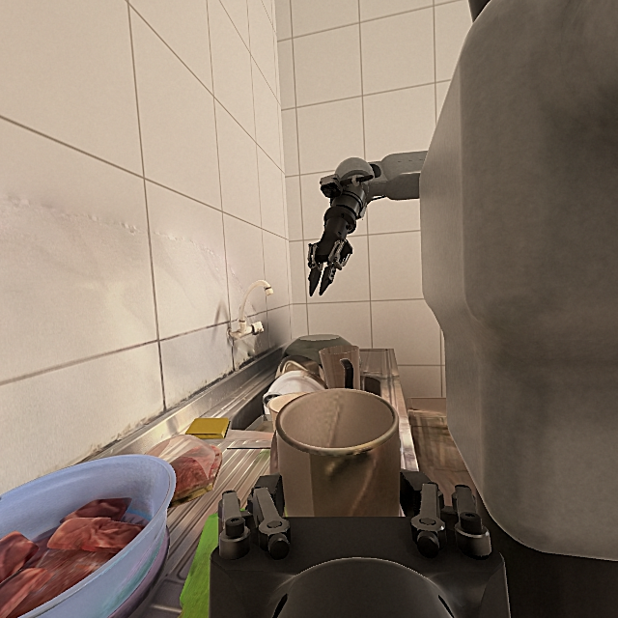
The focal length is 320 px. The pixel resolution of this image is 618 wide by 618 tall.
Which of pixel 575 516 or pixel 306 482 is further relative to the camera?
pixel 575 516

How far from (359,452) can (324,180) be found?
1.989ft

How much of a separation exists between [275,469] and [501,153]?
26.0cm

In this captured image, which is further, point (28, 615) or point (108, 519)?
point (108, 519)

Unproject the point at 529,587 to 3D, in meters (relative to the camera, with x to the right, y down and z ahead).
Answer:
(0.188, 0.237, 0.273)

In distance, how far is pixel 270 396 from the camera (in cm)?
94.4

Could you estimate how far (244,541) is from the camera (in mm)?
103

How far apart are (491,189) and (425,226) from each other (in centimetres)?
20.2

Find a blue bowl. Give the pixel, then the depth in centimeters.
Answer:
[60,498], 43.2 centimeters

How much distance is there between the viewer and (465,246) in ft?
0.689

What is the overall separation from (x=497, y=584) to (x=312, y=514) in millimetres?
93

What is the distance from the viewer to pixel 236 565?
0.098 metres

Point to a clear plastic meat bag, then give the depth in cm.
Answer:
(208,455), 57.2 cm

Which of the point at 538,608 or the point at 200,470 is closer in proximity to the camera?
the point at 538,608

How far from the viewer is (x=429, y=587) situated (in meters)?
0.077

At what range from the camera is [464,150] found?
0.206 m

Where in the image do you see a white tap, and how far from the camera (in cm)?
(258, 326), 105.5 cm

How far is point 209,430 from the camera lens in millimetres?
719

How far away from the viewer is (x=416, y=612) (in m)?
0.065

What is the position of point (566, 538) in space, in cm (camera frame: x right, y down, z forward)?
(17.4, 15.5, 21.7)
